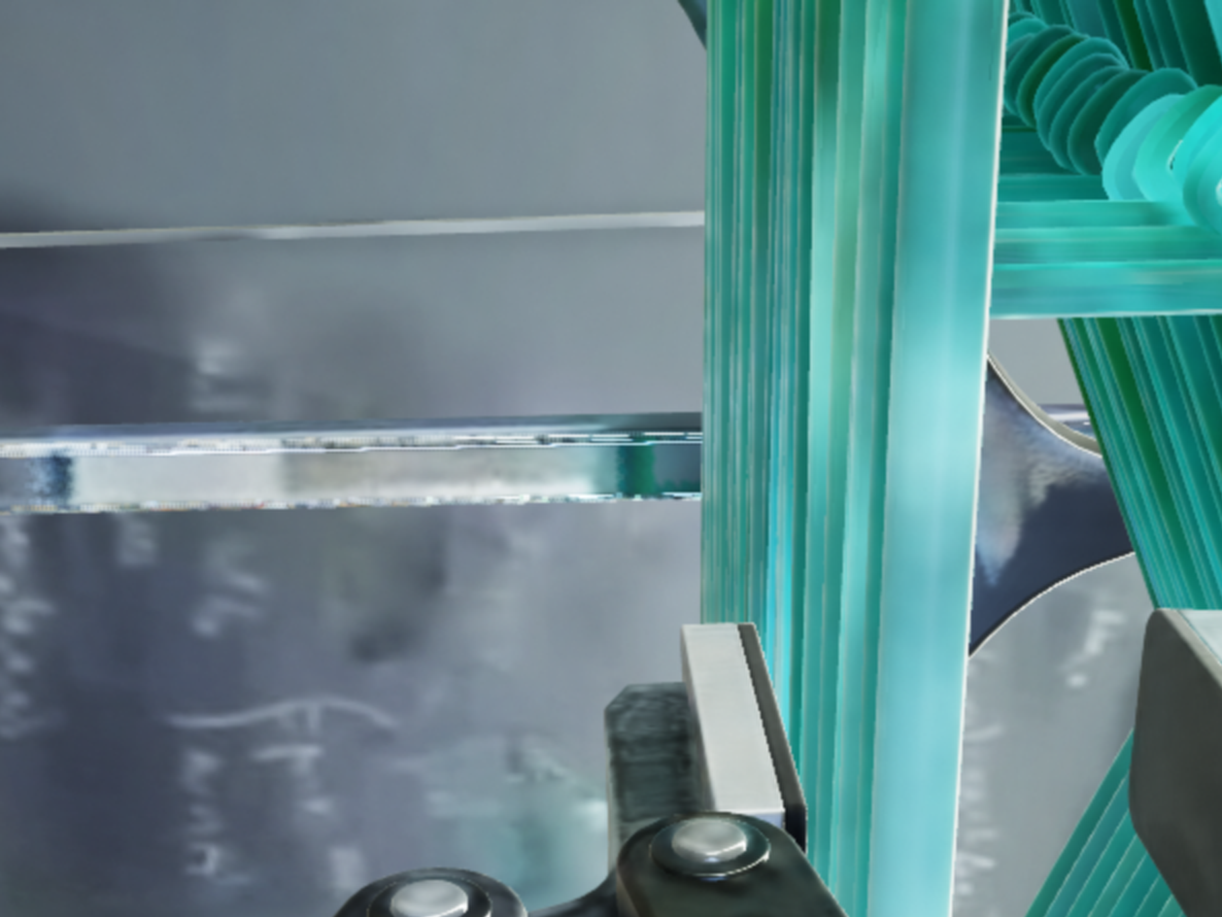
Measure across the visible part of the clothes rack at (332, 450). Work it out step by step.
True span ≈ 3.0 cm
Edge pixels: (241, 422), (243, 508)
Span in the image = √((243 - 241)² + (508 - 422)²) = 86 px
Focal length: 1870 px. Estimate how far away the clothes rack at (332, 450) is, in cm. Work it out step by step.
Depth = focal length · true span / span in the image = 1870 · 3.0 / 86 = 65.2 cm
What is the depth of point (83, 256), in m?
1.537
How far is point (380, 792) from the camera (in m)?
1.941
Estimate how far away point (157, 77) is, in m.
1.441
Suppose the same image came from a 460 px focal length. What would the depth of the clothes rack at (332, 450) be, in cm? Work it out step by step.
Depth = focal length · true span / span in the image = 460 · 3.0 / 86 = 16.0 cm
